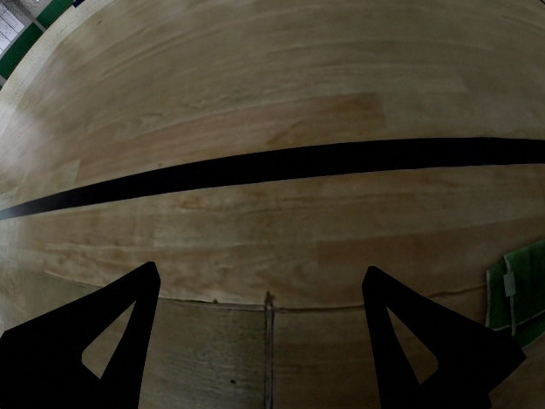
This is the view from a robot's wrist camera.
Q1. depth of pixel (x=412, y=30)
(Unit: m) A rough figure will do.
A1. 0.30 meters.

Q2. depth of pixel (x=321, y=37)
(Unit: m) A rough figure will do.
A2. 0.33 meters.

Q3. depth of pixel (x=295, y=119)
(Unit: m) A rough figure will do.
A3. 0.29 meters.

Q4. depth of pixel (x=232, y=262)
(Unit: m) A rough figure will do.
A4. 0.25 meters.

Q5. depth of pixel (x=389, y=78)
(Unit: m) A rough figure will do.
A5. 0.28 meters.

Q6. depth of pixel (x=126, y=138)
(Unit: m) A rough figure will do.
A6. 0.37 meters.

